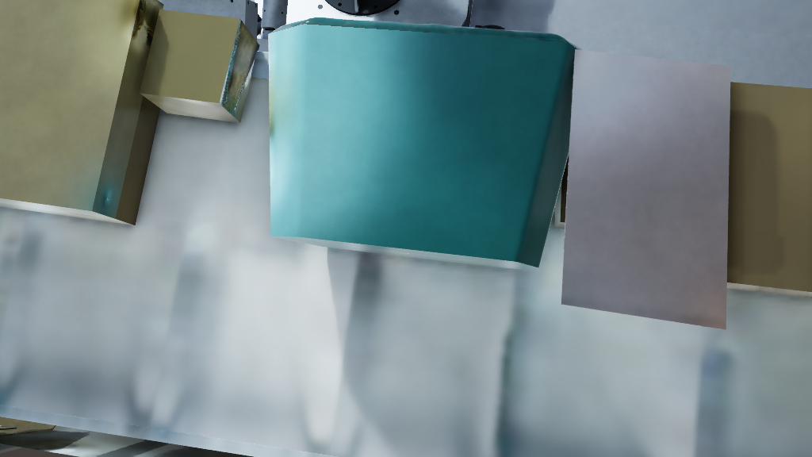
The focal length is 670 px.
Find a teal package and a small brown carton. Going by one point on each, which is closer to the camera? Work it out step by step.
Teal package: pixel (428, 181), depth ≈ 59.6 cm
Small brown carton: pixel (201, 53), depth ≈ 67.0 cm
Comparison: 59.6 < 67.0
Closer: teal package
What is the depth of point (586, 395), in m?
0.64
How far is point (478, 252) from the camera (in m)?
0.58
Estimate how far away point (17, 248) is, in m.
0.72
